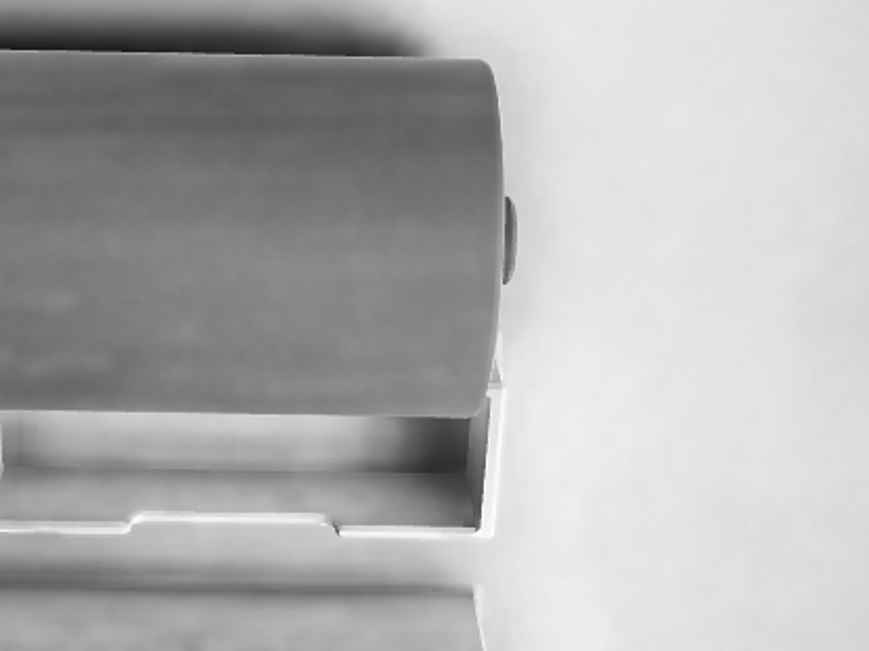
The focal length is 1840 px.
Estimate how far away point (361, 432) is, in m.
0.199
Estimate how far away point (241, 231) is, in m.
0.155
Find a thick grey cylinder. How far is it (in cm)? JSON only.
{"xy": [375, 174], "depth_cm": 15.5}
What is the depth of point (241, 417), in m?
0.198
